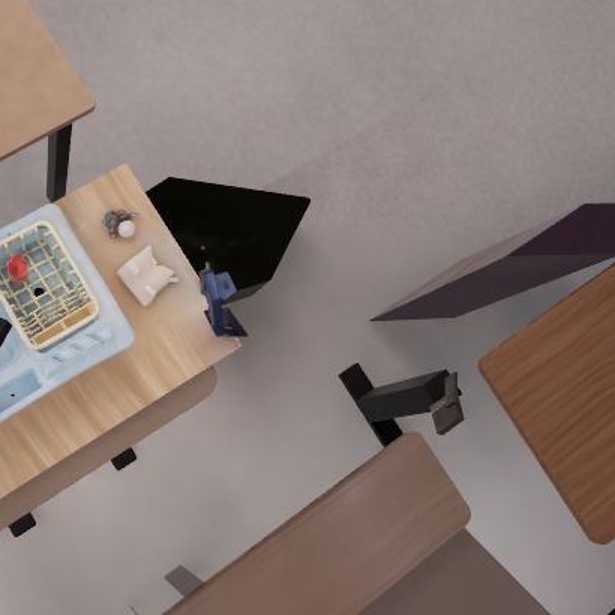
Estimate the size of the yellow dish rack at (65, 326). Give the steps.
True span: about 18.5 cm
Edge pixels: (10, 235), (67, 334)
Span in pixels = sqrt((67 - 10)^2 + (334 - 235)^2) = 114 px
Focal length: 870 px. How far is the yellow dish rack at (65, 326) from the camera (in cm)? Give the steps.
Distance from the camera = focal length * true span / span in pixels = 870 * 18.5 / 114 = 141.2 cm
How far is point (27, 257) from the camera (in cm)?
145.0
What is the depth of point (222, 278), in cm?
148.3
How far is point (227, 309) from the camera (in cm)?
153.5
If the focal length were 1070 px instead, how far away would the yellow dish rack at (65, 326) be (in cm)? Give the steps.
Distance from the camera = focal length * true span / span in pixels = 1070 * 18.5 / 114 = 173.6 cm
